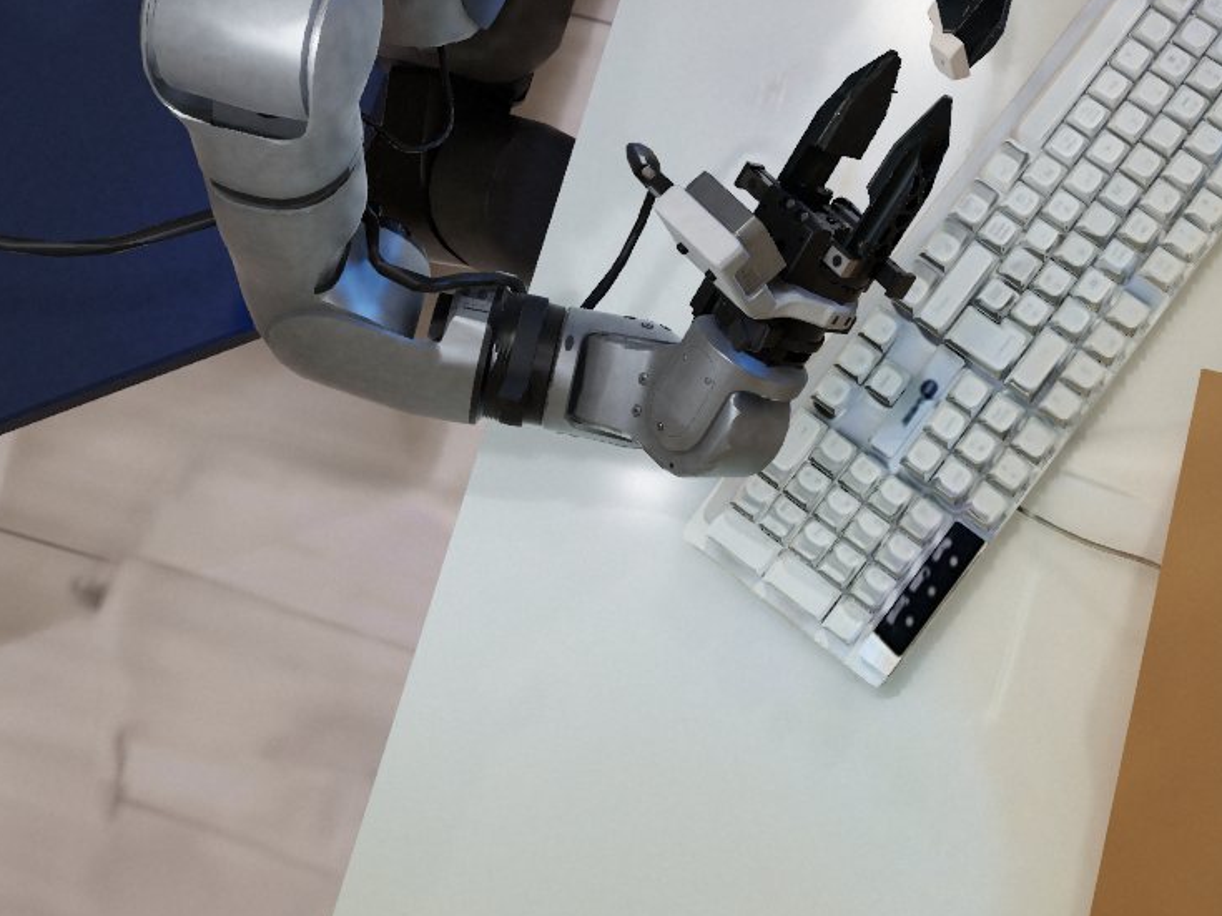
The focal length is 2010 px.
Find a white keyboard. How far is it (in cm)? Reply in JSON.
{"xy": [1008, 363], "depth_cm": 100.1}
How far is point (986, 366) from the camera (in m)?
1.00
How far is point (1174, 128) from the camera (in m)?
1.02
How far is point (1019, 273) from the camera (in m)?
1.01
